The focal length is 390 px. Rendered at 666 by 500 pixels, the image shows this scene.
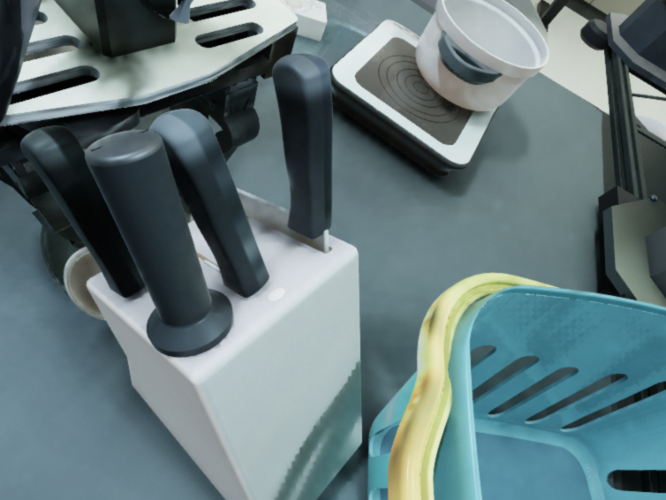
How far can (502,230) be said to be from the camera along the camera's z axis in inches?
15.84

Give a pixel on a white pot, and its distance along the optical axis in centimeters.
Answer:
(484, 70), 36.3 centimeters

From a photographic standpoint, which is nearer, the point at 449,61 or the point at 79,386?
the point at 79,386

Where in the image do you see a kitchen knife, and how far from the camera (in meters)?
[246, 278], 0.113 meters

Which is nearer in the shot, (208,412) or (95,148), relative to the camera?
(95,148)

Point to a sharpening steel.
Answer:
[162,266]

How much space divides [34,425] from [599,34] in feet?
3.027

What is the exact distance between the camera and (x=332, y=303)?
0.137 m

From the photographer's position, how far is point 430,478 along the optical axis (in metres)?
0.120

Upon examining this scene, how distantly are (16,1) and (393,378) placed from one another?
10.43 inches

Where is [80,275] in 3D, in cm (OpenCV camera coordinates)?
(-9.8, 1.0, 14.2)

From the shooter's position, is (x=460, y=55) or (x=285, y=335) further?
(x=460, y=55)

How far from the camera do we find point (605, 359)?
0.228 metres

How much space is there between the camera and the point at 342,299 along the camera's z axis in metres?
0.141

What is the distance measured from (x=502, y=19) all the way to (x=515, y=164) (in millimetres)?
146

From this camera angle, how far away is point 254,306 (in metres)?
0.116

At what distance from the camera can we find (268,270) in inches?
5.08

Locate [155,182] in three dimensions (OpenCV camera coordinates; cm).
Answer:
(-3.6, -1.4, 7.8)

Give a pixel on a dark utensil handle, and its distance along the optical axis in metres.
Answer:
(301, 151), 0.114 metres

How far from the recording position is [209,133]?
0.298 ft

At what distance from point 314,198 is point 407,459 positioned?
0.086 m
